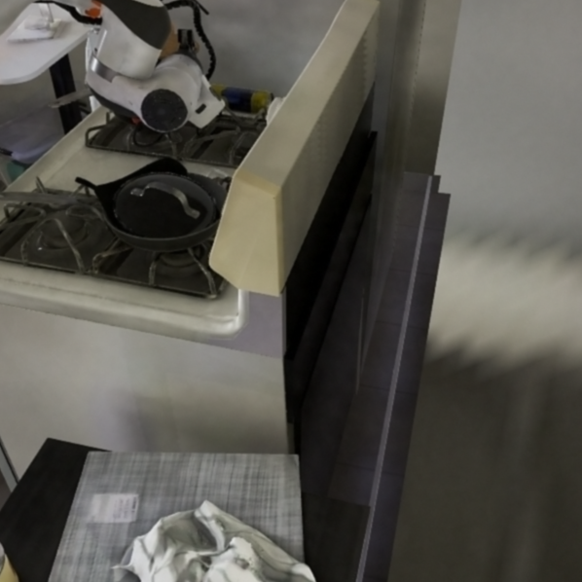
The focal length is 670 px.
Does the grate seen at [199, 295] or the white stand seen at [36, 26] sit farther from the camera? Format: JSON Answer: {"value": "white stand"}
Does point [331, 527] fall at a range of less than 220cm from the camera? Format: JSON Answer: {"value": true}
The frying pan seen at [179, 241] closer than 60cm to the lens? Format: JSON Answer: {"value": false}
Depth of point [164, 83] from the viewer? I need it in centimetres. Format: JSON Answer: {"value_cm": 103.5}
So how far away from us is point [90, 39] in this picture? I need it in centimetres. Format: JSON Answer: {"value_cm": 162.5}
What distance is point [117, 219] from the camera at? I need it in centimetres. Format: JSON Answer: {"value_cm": 107.9}
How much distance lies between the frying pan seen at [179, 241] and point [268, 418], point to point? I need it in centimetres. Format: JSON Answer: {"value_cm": 31.2}
